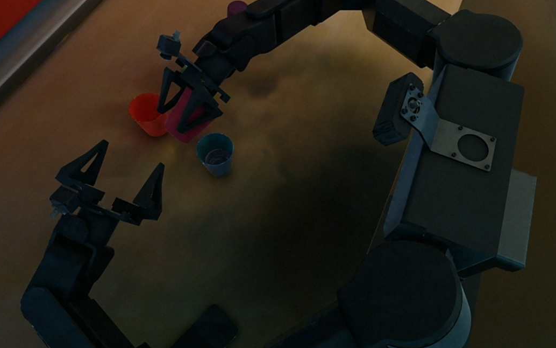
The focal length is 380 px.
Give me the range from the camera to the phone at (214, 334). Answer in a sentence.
It's roughly 709 mm from the lens.
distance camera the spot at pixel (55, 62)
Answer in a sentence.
I'd estimate 976 mm.
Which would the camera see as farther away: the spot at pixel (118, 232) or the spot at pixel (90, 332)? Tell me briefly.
Looks like the spot at pixel (118, 232).
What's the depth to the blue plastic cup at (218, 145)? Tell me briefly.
Somewhere near 834 mm.
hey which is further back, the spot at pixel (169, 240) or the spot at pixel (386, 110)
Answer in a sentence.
The spot at pixel (169, 240) is deeper.
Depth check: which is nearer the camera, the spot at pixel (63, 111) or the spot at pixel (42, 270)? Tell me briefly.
The spot at pixel (42, 270).
